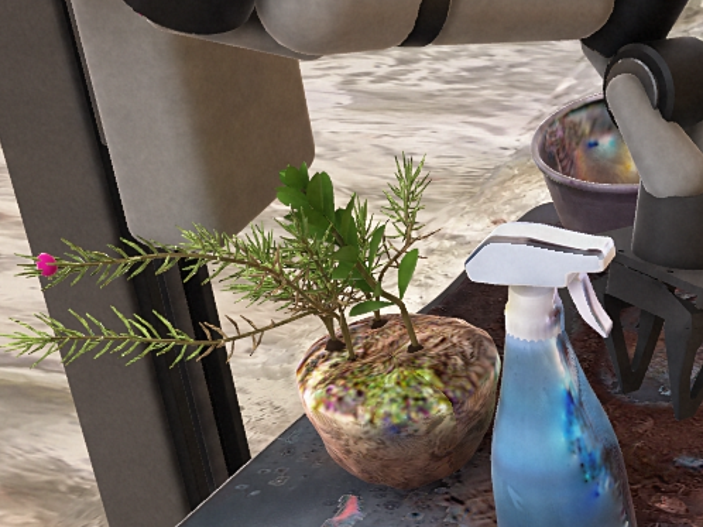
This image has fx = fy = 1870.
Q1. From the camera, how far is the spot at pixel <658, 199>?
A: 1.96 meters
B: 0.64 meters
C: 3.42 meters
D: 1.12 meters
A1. D

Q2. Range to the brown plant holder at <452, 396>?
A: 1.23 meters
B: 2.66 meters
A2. A

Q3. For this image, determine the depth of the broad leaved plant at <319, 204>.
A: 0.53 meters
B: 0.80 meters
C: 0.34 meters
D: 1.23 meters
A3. D

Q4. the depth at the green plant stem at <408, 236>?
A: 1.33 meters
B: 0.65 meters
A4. A

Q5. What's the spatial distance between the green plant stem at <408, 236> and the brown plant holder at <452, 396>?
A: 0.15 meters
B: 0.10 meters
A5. A

